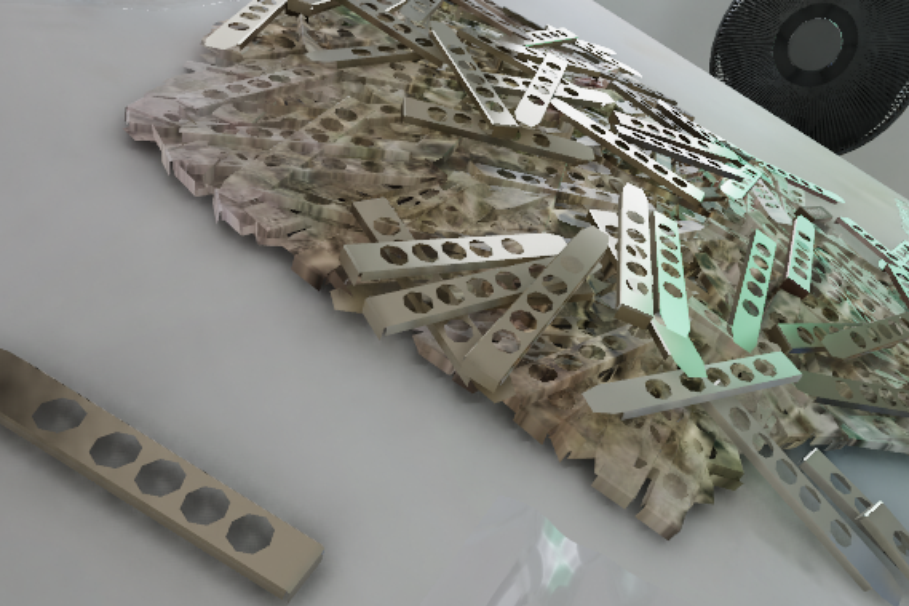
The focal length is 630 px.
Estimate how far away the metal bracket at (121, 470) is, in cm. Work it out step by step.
Real size: about 1.8 cm
Opposite edges: (108, 492), (144, 435)
Size in pixels = sqrt((144 - 108)^2 + (492 - 435)^2) = 67 px
Distance from the camera = focal length * real size / size in pixels = 630 * 1.8 / 67 = 16.9 cm
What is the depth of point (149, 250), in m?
0.245
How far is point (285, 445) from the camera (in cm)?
21.0
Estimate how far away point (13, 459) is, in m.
0.174
